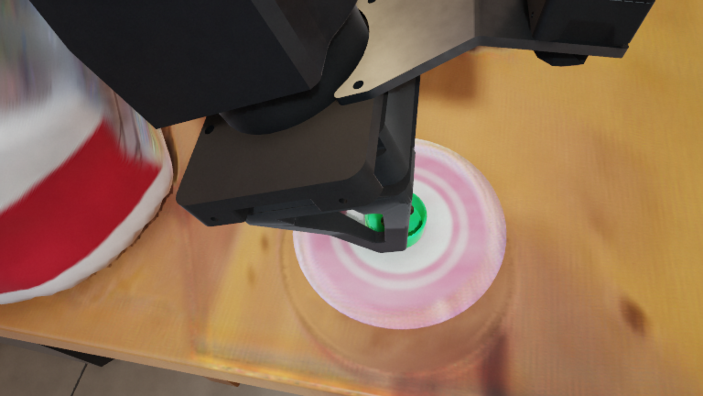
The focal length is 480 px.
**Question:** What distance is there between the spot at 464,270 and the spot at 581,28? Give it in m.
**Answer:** 0.131 m

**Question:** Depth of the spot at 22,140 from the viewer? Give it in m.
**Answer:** 0.153 m

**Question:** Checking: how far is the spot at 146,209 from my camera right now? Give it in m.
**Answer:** 0.239 m

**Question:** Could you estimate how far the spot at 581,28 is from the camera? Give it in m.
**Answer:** 0.122 m

